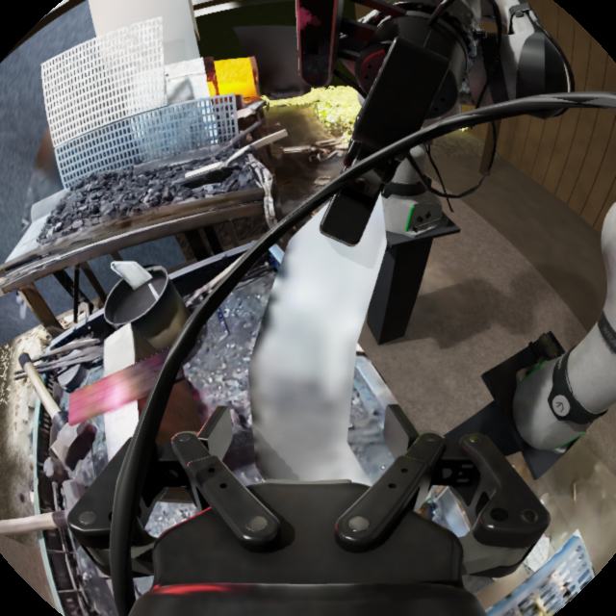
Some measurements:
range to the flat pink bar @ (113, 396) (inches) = 13
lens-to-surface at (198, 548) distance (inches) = 2
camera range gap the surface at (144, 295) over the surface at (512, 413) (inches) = 11
